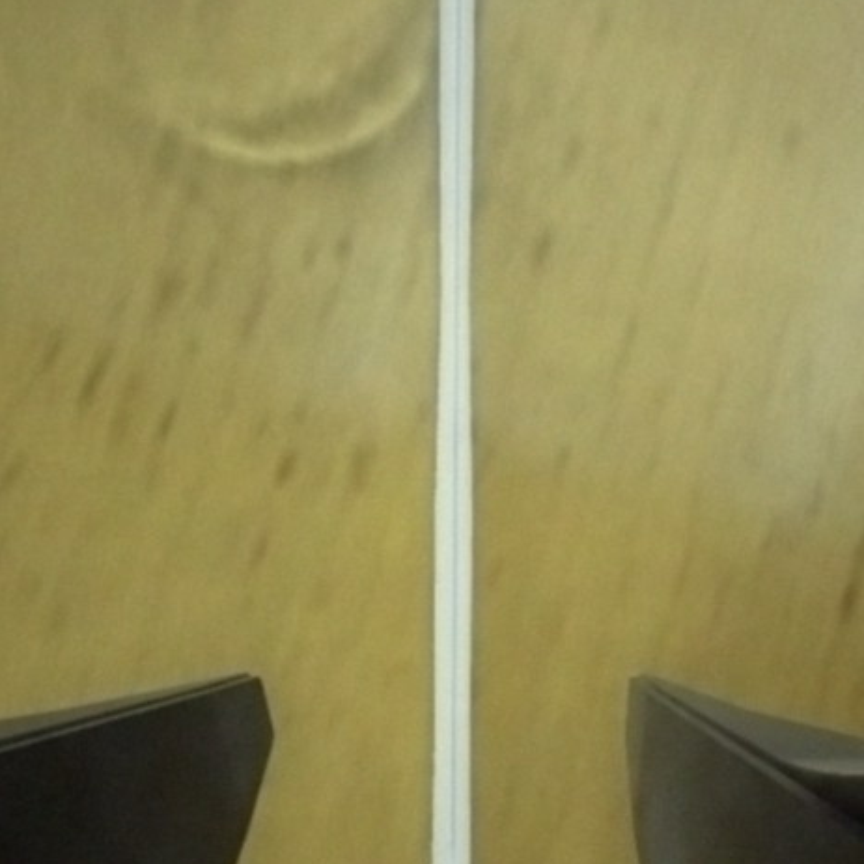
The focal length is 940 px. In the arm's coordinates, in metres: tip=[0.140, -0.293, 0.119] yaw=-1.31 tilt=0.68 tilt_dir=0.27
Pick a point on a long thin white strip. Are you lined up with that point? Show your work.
Long thin white strip: pixel (456, 422)
Where the gripper would land, going straight down: (472, 655)
Gap right in the picture ≈ -0.003 m
Gap up in the picture ≈ 0.040 m
Picture right, in the arm's axes = (cos(yaw), sin(yaw)) = (cos(-1.31), sin(-1.31)) = (0.258, -0.966)
Picture up, in the arm's axes = (-sin(yaw), cos(yaw)) = (0.966, 0.258)
Move = gap right · picture right + gap up · picture up = -0.003 · (0.258, -0.966) + 0.040 · (0.966, 0.258) = (0.038, 0.013) m
Goal = tip + move = (0.140, -0.293) + (0.038, 0.013) = (0.178, -0.280) m
Distance to move = √(0.038² + 0.013²) = 0.040 m
Lined up (within 0.02 m)? 0.040 ≥ 0.02, so no
